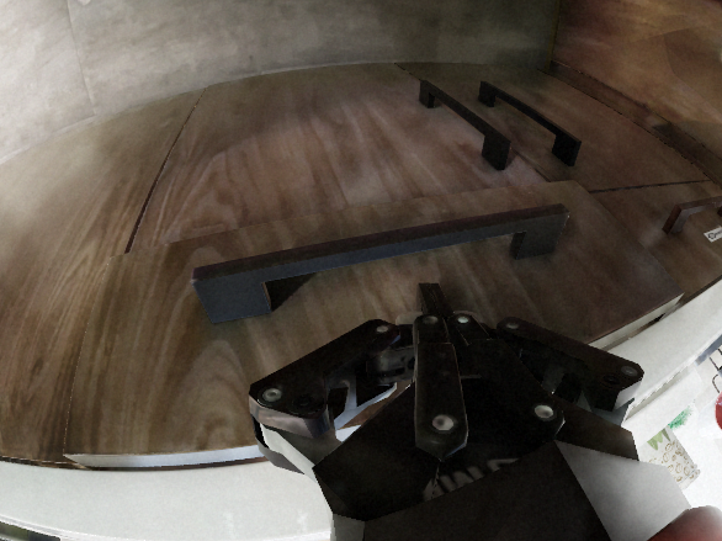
the spot at (470, 197) depth along approach from fingertips: 4.0 inches.
the spot at (569, 191) depth along approach from fingertips: 4.6 inches.
the spot at (481, 286) depth along approach from fingertips: 0.8 inches.
Aim at the spot at (470, 197) image vertical direction: Up.
fingertip-to-spot at (569, 191) lateral offset: 6.0 inches right.
the spot at (569, 191) above/below tool axis (wrist cam): 1.9 inches up.
the spot at (470, 197) left-right relation to gripper: Right.
lateral gap from the gripper to the spot at (481, 286): 1.4 inches right.
